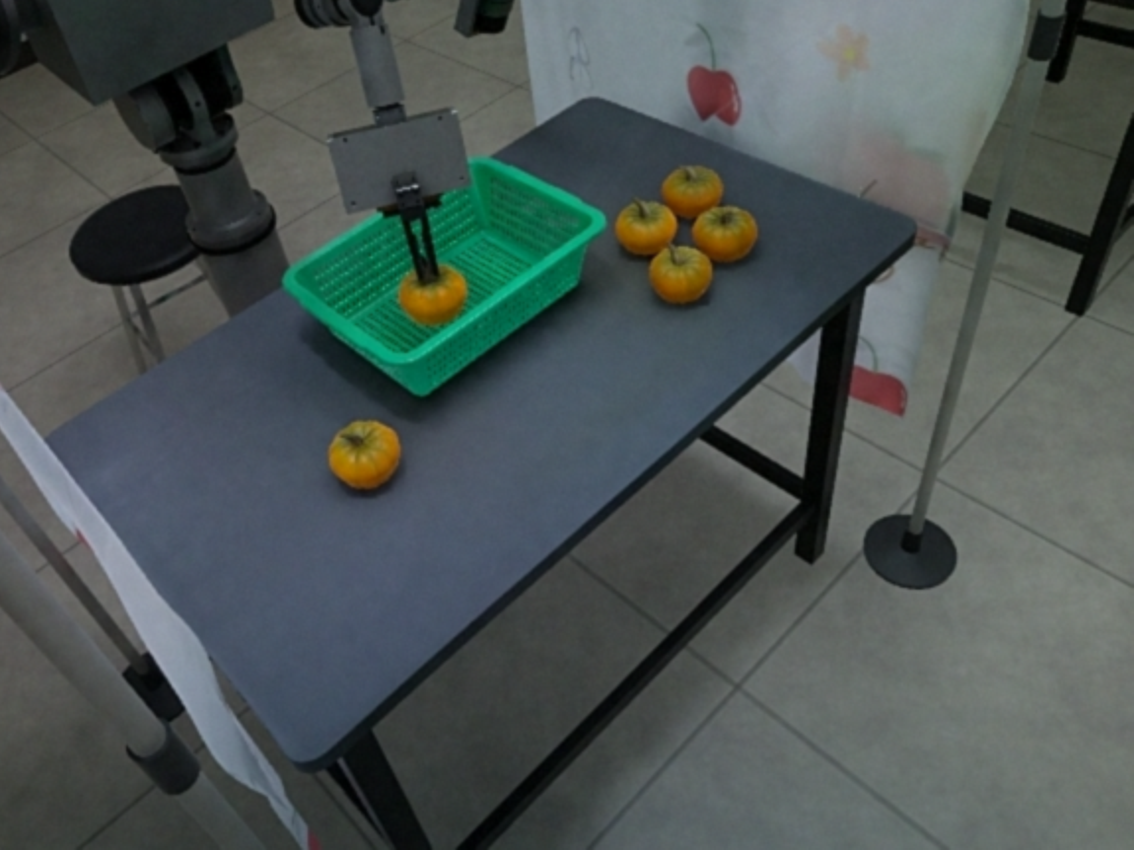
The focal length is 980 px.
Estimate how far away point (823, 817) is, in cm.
148.5
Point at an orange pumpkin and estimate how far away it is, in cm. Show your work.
Location: (452, 292)
Opposite edges: (405, 276), (460, 313)
Apparent size = sqrt((460 - 405)**2 + (313 - 276)**2) = 66 px
Actual size ~ 7.8 cm
Depth = focal length * actual size / apparent size = 980 * 7.8 / 66 = 115.8 cm
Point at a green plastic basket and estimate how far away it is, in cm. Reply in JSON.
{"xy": [314, 300], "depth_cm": 117.6}
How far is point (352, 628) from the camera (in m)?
0.966
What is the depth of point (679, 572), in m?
1.822
